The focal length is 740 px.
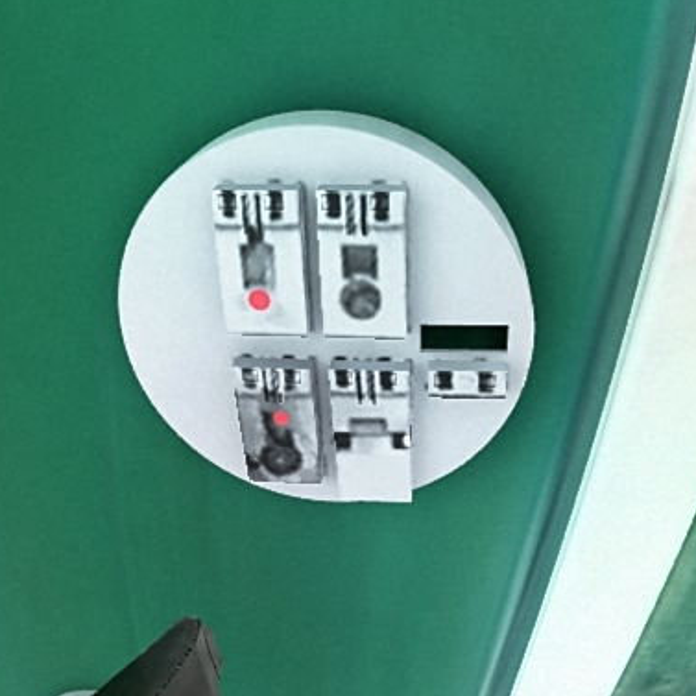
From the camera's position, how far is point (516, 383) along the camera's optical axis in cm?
18.1

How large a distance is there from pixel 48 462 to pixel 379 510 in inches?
4.40

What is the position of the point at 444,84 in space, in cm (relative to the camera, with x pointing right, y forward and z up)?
(2.1, 16.3, 6.1)

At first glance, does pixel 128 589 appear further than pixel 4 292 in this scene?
Yes

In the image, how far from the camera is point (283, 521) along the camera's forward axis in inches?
9.24

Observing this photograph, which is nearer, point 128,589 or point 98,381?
point 98,381

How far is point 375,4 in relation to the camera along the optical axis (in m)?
0.156

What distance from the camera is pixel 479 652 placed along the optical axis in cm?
25.9

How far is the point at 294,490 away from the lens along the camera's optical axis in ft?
0.677

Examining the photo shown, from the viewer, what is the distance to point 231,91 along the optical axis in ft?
0.558

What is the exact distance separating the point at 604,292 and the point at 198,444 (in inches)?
4.62

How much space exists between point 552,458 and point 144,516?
13.5cm

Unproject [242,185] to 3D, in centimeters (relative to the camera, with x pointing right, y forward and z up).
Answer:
(-2.4, 16.3, 3.6)

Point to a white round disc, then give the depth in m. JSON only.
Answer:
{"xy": [353, 259], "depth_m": 0.165}

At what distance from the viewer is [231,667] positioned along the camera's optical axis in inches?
11.01

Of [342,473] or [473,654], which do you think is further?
[473,654]

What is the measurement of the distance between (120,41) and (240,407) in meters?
0.096

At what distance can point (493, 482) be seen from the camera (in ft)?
0.713
